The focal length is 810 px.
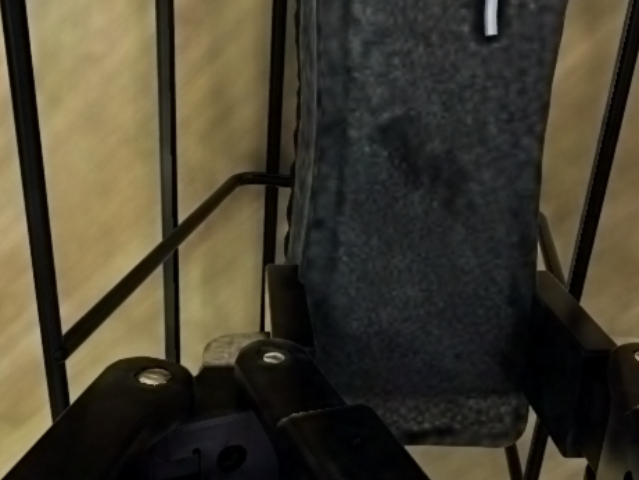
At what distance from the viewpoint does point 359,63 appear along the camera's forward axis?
0.149m

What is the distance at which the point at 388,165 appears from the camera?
0.503 feet

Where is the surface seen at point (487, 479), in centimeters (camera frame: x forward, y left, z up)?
(27.8, -5.7, -8.1)

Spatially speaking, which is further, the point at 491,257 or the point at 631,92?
the point at 631,92

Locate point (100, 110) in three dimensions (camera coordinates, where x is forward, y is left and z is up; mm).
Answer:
(245, 67, 39)

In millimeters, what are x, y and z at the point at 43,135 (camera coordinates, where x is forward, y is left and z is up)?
(251, 86, 33)

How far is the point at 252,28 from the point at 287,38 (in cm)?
1.0

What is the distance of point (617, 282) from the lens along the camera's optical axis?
242mm

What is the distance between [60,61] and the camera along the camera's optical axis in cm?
24.1

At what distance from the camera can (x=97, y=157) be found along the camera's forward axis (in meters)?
0.252

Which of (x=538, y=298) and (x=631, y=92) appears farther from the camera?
(x=631, y=92)

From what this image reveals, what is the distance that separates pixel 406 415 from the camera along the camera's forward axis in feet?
0.536

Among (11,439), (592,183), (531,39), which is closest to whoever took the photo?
(531,39)

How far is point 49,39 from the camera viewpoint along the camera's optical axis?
0.782 ft

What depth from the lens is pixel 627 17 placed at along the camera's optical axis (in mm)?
163

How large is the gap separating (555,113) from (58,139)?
147 millimetres

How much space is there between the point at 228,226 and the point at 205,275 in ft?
0.064

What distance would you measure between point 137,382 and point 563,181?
15.3 centimetres

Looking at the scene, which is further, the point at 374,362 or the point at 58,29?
the point at 58,29

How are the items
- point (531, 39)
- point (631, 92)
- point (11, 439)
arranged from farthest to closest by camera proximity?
point (11, 439), point (631, 92), point (531, 39)

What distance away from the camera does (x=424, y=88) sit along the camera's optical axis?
0.496ft

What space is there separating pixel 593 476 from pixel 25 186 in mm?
106

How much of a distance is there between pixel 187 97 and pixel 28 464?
0.158 meters
